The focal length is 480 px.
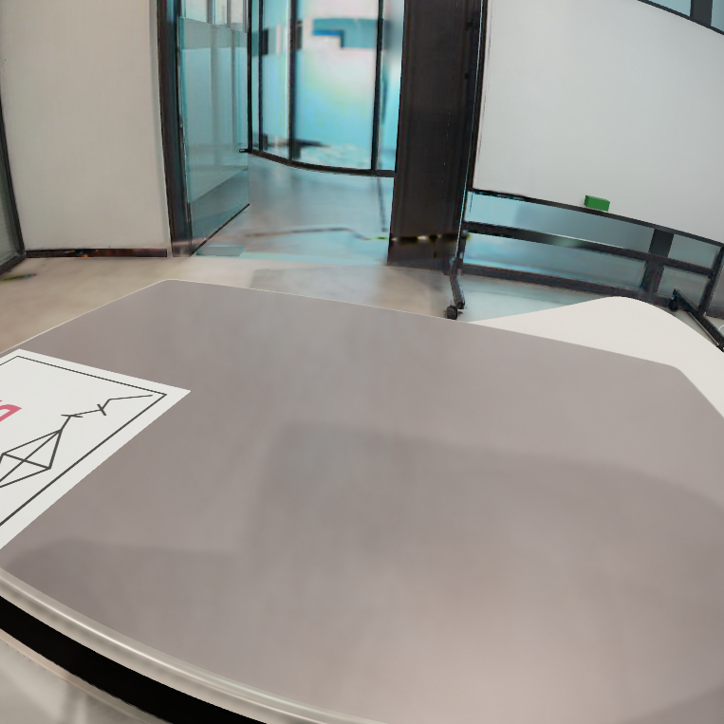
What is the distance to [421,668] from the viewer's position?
2.82 inches

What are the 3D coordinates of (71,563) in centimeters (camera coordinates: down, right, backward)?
(4.1, -5.9, -8.0)

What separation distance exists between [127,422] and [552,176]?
193.0cm

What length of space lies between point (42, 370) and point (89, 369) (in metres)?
0.020

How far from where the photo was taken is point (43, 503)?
0.306 ft

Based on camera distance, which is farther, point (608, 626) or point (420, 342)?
point (420, 342)

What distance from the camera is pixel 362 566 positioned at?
9.4 centimetres

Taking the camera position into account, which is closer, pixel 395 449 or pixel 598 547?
pixel 598 547

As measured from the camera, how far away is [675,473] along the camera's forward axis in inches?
5.42

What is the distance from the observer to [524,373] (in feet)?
0.668

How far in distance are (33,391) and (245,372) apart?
79 millimetres

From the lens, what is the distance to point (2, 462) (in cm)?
10.3

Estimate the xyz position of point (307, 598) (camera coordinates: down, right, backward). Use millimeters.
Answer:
(45, -10, -84)

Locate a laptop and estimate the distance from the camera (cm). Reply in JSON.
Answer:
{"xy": [380, 547], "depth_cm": 10.0}

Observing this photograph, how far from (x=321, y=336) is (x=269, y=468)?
103 mm

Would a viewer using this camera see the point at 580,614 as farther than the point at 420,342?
No

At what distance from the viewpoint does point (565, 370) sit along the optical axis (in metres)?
0.213

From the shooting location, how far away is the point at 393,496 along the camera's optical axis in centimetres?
11.7
